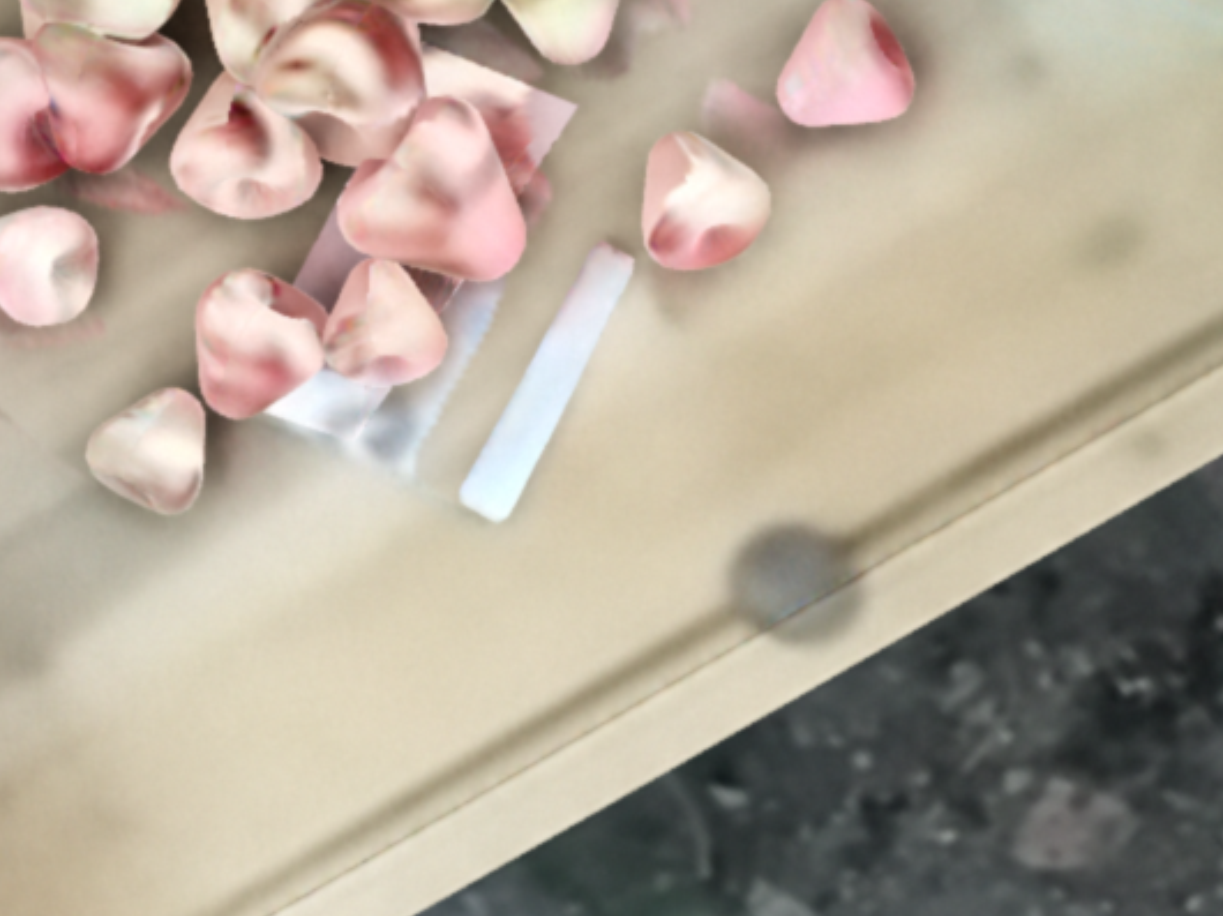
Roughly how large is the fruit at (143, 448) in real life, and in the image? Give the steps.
Actual size: about 2.8 cm
Endpoints: (88, 446), (202, 452)
Size in the image = sqrt((202 - 88)^2 + (452 - 446)^2) = 114 px
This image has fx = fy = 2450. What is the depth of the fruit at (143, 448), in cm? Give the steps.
Depth = focal length * actual size / size in the image = 2450 * 2.8 / 114 = 60.2 cm
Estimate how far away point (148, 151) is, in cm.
64.5
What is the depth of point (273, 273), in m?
0.644
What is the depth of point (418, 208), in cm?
60.0
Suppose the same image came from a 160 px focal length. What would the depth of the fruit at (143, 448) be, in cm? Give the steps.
Depth = focal length * actual size / size in the image = 160 * 2.8 / 114 = 3.9 cm
